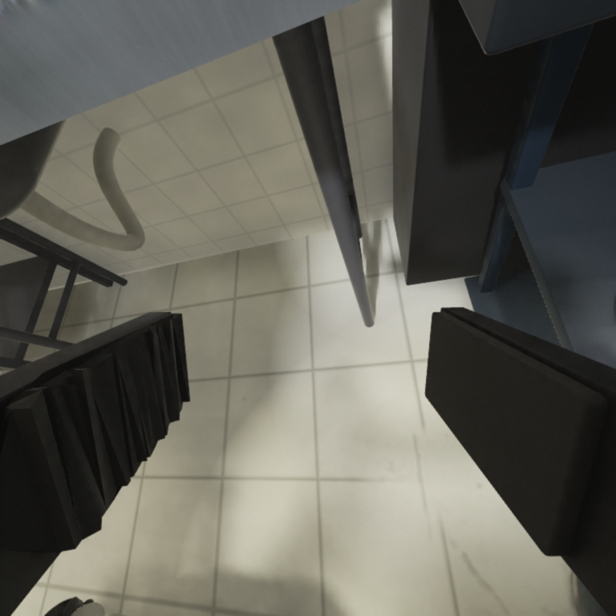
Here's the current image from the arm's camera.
Q1. Distance of the spot at (x=333, y=172) from the lens?
(a) 588 millimetres
(b) 340 millimetres
A1. (b) 340 millimetres

Q2. Any idea how far the spot at (x=22, y=315) is from the spot at (x=333, y=172)?
(a) 617 millimetres
(b) 1301 millimetres
A2. (b) 1301 millimetres

Q3. farther from camera: the spot at (x=7, y=154) than the spot at (x=11, y=281)?
(a) Yes
(b) No
A3. (b) No

Q4. Distance between the spot at (x=55, y=338) and the spot at (x=459, y=70) please
(a) 1346 millimetres
(b) 5513 millimetres
(c) 2724 millimetres
(d) 665 millimetres
A4. (a) 1346 millimetres

Q5. From the spot at (x=470, y=54), how far is the spot at (x=7, y=154)?
(a) 1066 millimetres
(b) 158 millimetres
(c) 565 millimetres
(d) 299 millimetres
A5. (c) 565 millimetres

Q6. Is the spot at (x=459, y=70) at a shallower depth than the spot at (x=55, y=338)?
(a) Yes
(b) No
A6. (a) Yes

Q7. The spot at (x=470, y=54) — depth?
(a) 2255 millimetres
(b) 1198 millimetres
(c) 338 millimetres
(d) 637 millimetres
A7. (c) 338 millimetres

Q8. From the camera's point of view, is the spot at (x=22, y=315) more than 650 millimetres away?
(a) Yes
(b) No
A8. (a) Yes

